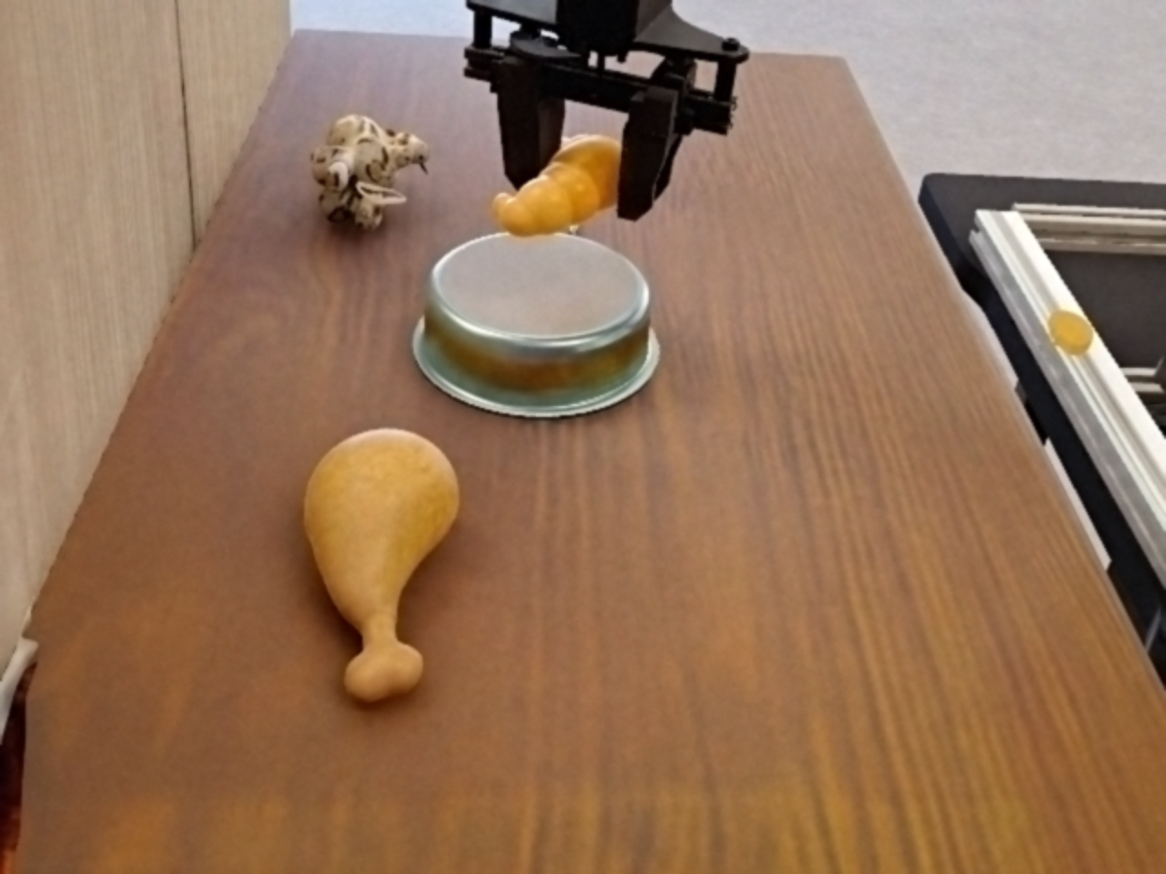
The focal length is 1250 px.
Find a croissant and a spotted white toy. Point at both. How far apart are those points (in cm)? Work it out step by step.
Croissant: at (582, 172), depth ≈ 44.5 cm
Spotted white toy: at (354, 153), depth ≈ 56.2 cm
Offset across the image ≈ 10.8 cm
Depth offset = 56.2 − 44.5 = 11.7 cm
Straight-line distance = √(offset across the image² + depth offset²) = √(10.8² + 11.7²) = 15.9 cm
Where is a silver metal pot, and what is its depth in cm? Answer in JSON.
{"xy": [552, 359], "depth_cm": 45.7}
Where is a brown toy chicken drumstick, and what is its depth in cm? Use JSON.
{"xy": [407, 508], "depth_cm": 37.8}
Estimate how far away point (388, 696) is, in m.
0.36
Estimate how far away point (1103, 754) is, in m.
0.36
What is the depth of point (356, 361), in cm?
49.2
